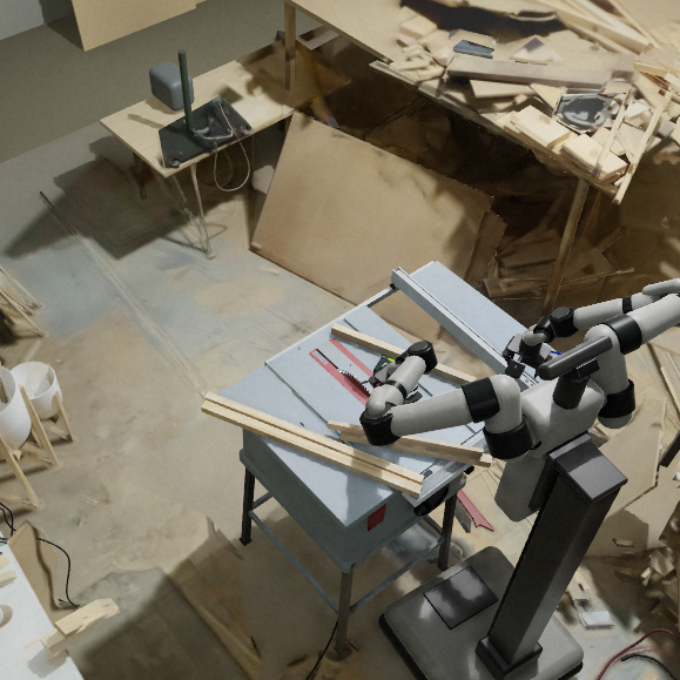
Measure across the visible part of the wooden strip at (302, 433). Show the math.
Actual span ≈ 65.0 cm
Opposite edges: (205, 395), (422, 480)
Span in pixels = sqrt((422 - 205)^2 + (480 - 395)^2) = 233 px
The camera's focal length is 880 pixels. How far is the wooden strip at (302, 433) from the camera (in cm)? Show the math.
Distance from the camera = focal length * actual span / span in pixels = 880 * 65.0 / 233 = 245.5 cm
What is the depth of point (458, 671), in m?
2.726
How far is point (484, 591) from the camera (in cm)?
288.5
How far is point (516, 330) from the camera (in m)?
2.670
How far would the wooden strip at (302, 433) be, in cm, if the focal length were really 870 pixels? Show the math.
Distance from the camera = focal length * actual span / span in pixels = 870 * 65.0 / 233 = 242.7 cm
